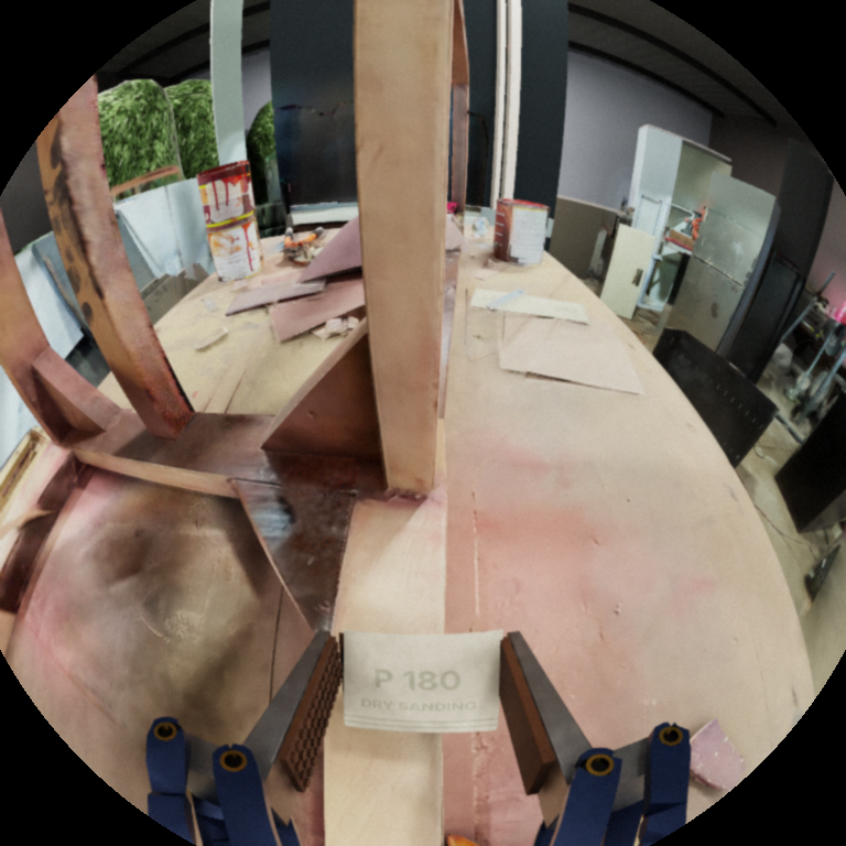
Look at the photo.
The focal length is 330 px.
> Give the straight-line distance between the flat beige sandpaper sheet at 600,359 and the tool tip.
roughly 0.376 m
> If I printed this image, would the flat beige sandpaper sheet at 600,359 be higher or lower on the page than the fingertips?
higher
